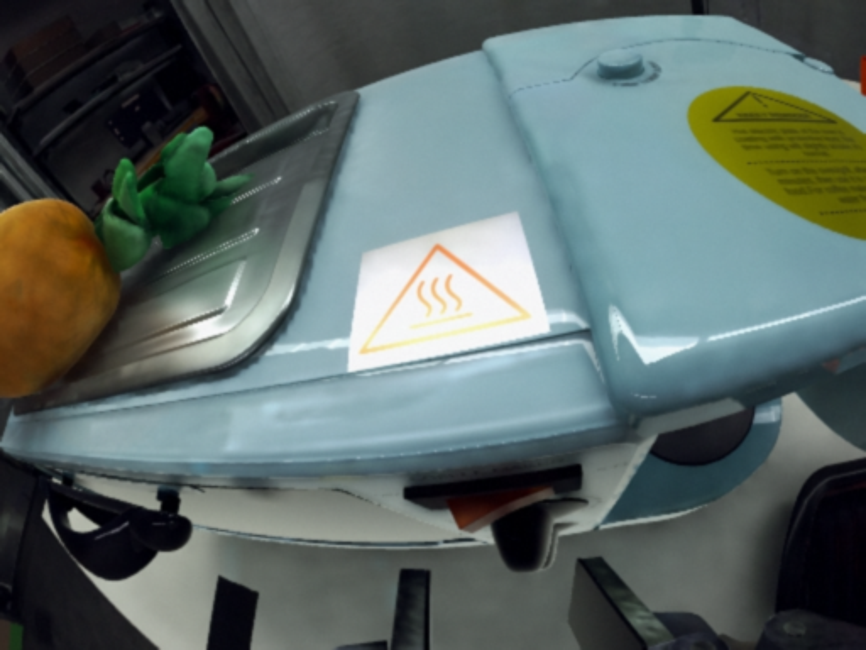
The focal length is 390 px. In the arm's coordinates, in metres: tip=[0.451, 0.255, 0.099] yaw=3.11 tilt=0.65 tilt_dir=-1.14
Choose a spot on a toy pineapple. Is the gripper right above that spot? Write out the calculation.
Toy pineapple: pixel (49, 278)
Where the gripper would land: (542, 580)
Offset right in the picture ≈ -0.144 m
Offset up in the picture ≈ 0.080 m
Picture right, in the arm's axes = (cos(yaw), sin(yaw)) = (cos(3.11), sin(3.11)) = (-1.000, 0.032)
Picture up, in the arm's axes = (-sin(yaw), cos(yaw)) = (-0.032, -1.000)
Move = offset right × picture right + offset up × picture up = -0.144 × (-1.000, 0.032) + 0.080 × (-0.032, -1.000) = (0.141, -0.085) m
Goal = tip + move = (0.451, 0.255) + (0.141, -0.085) = (0.592, 0.170) m
Length of the move = √(0.141² + (-0.085)²) = 0.165 m
Lined up (within 0.02 m)? 0.165 ≥ 0.02, so no
